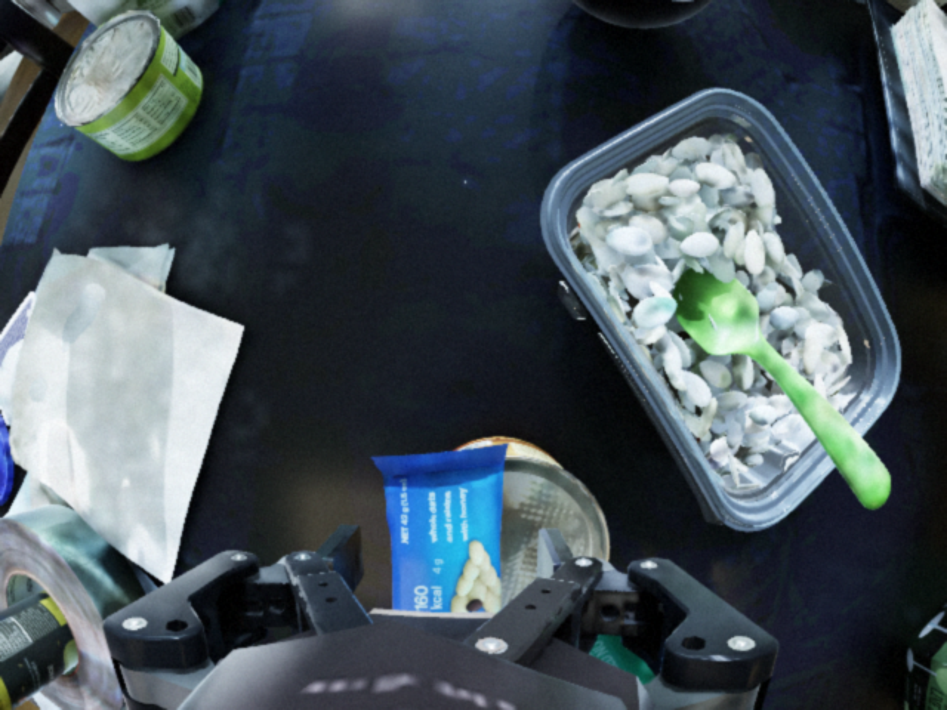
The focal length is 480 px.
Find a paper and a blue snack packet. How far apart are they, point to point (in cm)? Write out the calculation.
Paper: at (136, 432), depth ≈ 22.9 cm
Blue snack packet: at (432, 511), depth ≈ 17.1 cm
Difference in the image plane ≈ 18.2 cm
Depth difference = 22.9 - 17.1 = 5.8 cm
Straight-line distance = sqrt(difference in the image plane^2 + depth difference^2) = sqrt(18.2^2 + 5.8^2) = 19.1 cm
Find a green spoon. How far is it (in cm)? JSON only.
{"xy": [875, 484], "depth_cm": 16.3}
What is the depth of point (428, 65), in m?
0.252
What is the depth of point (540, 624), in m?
0.084
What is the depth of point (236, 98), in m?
0.250
